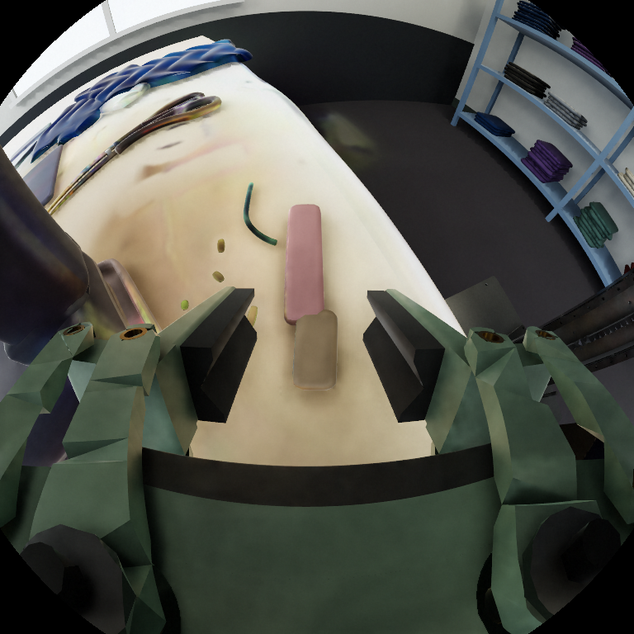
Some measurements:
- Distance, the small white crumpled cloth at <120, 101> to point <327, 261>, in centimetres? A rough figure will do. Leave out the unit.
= 43
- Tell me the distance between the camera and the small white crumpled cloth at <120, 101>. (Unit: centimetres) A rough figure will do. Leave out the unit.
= 22
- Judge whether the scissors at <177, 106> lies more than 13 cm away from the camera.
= yes
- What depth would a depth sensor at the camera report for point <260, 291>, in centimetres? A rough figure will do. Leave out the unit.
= 13
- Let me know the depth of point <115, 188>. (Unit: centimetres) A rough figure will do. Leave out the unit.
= 16
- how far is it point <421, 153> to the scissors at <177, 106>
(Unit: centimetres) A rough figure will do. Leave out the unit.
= 182
